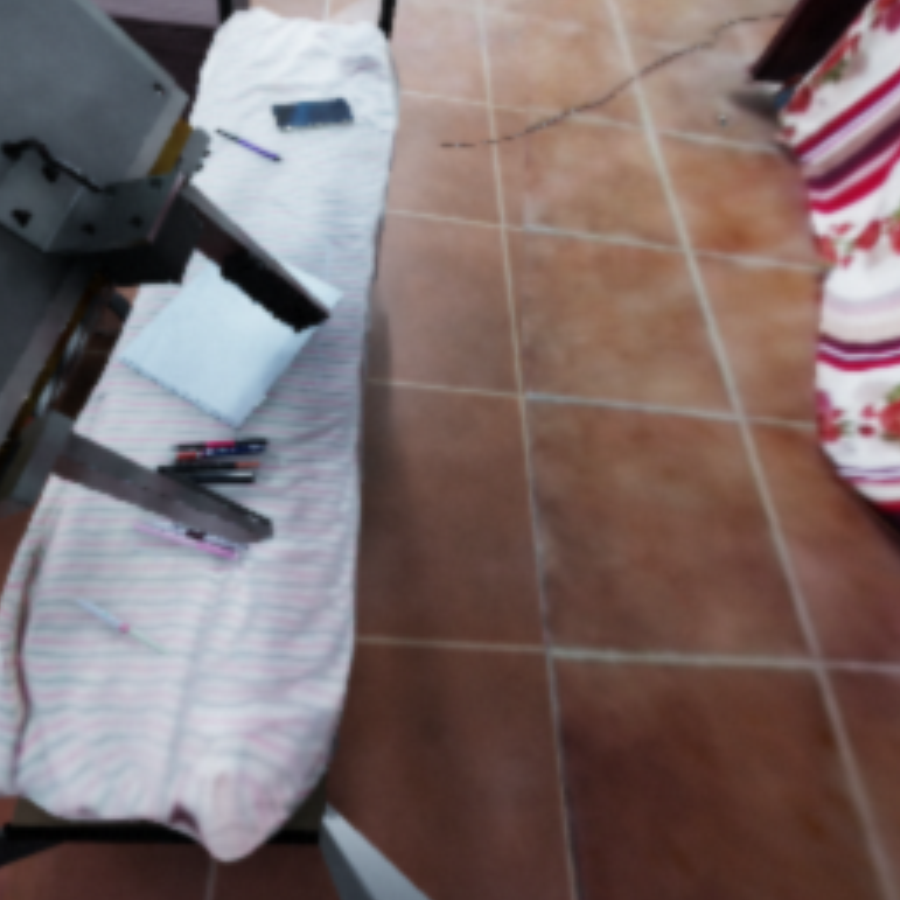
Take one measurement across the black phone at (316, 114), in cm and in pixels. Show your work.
True span ≈ 15.5 cm
Edges: (273, 119), (349, 111)
Span in the image = √((349 − 273)² + (119 − 111)²) = 76 px
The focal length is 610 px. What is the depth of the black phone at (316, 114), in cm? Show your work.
Depth = focal length × true span / span in the image = 610 × 15.5 / 76 = 124.4 cm
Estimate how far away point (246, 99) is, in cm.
122.3
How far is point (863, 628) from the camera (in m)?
1.36
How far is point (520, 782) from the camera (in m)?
1.11
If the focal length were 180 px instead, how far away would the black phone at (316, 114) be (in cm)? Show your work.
Depth = focal length × true span / span in the image = 180 × 15.5 / 76 = 36.7 cm
